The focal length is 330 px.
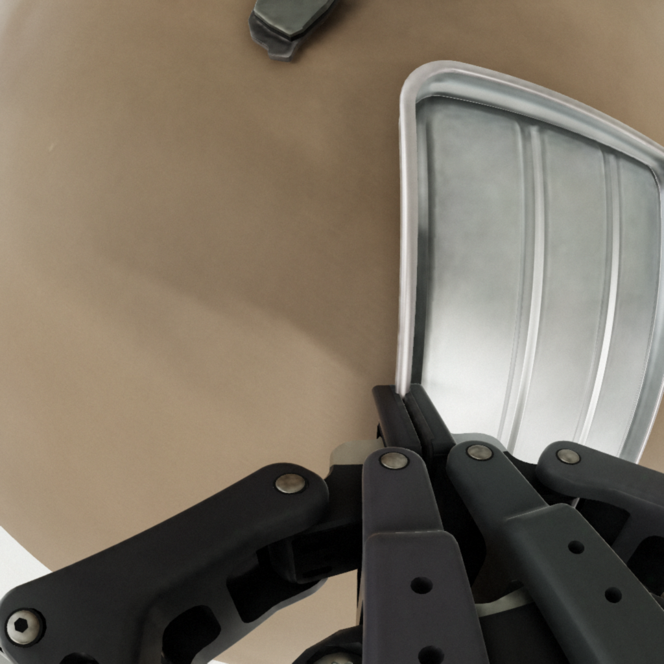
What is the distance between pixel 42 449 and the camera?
151mm

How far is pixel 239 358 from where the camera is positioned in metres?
0.137

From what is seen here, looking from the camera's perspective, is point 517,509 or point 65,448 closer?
point 517,509

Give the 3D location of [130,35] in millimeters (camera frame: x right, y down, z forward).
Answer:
(-103, -152, 100)

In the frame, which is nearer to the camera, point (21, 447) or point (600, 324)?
point (600, 324)

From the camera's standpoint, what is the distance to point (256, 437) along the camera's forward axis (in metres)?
0.144

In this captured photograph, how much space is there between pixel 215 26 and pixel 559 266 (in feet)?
0.587

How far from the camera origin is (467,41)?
103 millimetres

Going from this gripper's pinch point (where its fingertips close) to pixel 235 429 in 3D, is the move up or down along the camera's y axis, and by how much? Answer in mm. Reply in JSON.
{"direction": "down", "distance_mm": 19}

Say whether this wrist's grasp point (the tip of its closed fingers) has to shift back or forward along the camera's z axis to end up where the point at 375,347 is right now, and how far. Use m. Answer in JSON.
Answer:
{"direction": "forward", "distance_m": 0.030}

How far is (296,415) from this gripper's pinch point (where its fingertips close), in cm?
5.3

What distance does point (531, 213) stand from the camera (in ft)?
0.311

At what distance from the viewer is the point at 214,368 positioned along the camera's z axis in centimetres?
13.8

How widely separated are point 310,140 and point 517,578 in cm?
14.0

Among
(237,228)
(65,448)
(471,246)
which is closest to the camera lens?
(471,246)

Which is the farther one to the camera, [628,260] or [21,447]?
[21,447]

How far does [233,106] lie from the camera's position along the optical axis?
0.112m

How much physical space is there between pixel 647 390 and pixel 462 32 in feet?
0.637

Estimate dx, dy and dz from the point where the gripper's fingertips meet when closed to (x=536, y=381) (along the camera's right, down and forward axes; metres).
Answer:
(0.056, -0.007, 0.004)

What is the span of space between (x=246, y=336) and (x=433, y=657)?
0.415ft

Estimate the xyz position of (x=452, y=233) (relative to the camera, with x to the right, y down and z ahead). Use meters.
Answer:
(0.037, -0.030, 0.094)

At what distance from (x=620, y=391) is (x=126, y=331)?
233 millimetres

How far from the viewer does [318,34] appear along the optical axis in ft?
0.340

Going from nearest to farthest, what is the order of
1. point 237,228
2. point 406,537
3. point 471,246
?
point 406,537
point 471,246
point 237,228

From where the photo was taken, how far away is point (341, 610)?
0.179 m

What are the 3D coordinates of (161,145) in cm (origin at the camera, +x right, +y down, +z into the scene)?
(-7.4, -8.1, 11.6)

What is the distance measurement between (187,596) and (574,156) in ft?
0.518
